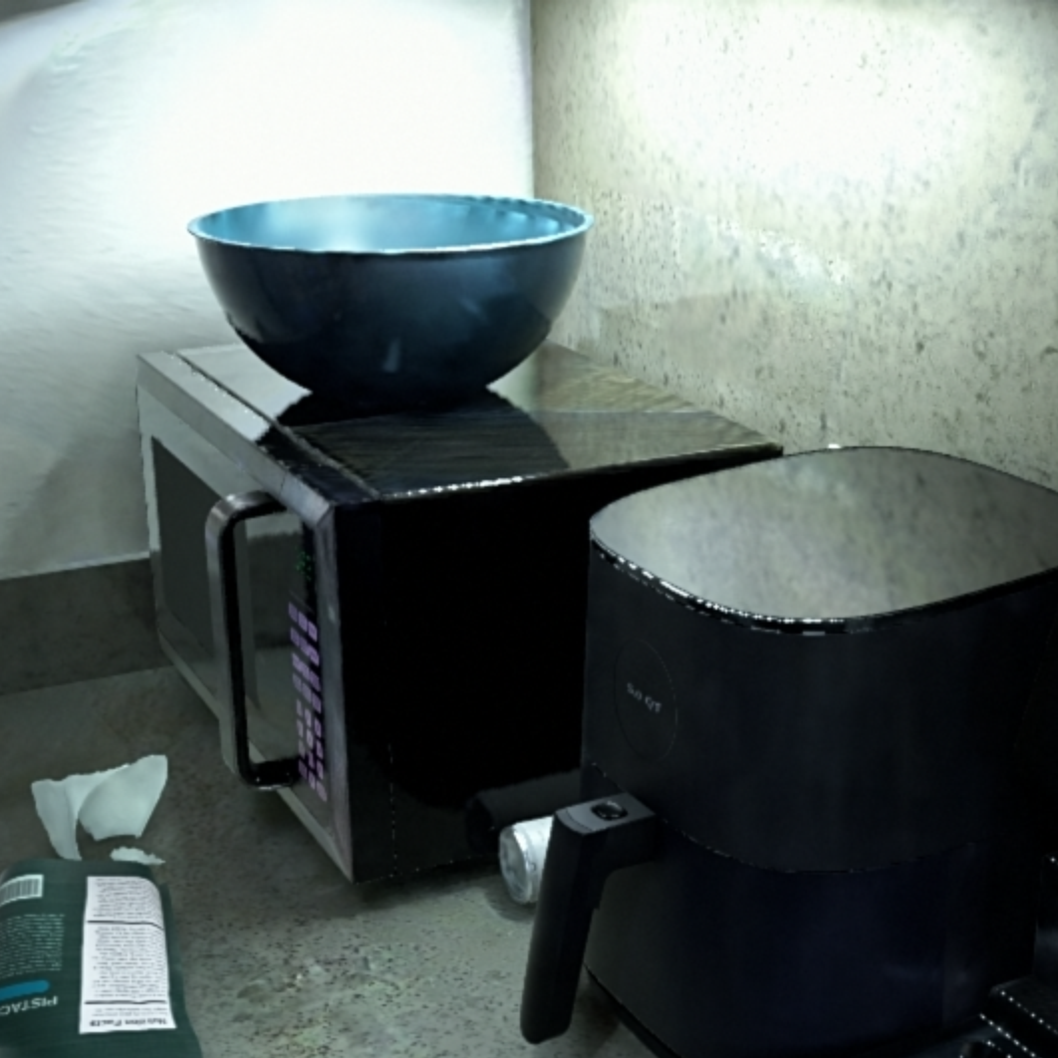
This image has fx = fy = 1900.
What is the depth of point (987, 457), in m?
1.19
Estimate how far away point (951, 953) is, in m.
1.00
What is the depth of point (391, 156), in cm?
162.4
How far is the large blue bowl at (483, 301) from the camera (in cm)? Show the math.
Physical size ≈ 24.9 cm
Edges: (213, 297), (569, 297)
Size in the image = 569 - 213 = 356 px
Depth = focal length × physical size / size in the image = 1900 × 24.9 / 356 = 132.9 cm
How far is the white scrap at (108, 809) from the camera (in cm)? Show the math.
Physical size ≈ 8.1 cm
Edges: (44, 824), (159, 798)
Size in the image = √((159 - 44)² + (824 - 798)²) = 118 px
Depth = focal length × physical size / size in the image = 1900 × 8.1 / 118 = 130.4 cm
